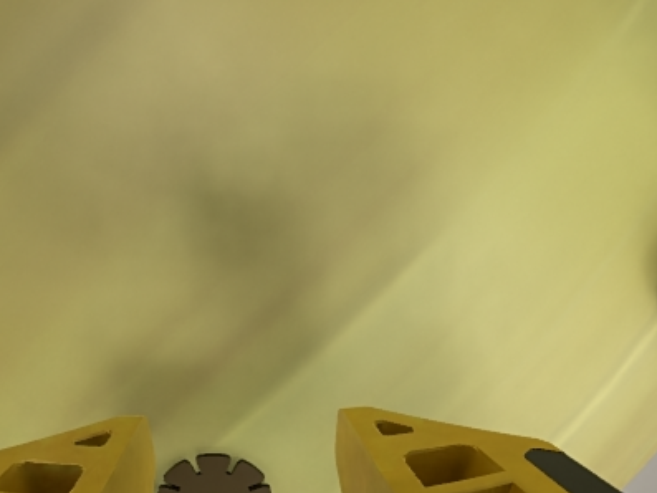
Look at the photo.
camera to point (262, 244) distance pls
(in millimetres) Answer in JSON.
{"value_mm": 128}
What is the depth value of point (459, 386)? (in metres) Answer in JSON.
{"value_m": 0.148}
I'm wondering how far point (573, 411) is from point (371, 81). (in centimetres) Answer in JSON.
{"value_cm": 12.7}
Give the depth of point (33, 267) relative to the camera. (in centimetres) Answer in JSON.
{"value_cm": 11.7}
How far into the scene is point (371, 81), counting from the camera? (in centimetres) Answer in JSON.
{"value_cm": 12.5}
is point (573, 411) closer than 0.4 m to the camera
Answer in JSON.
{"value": true}
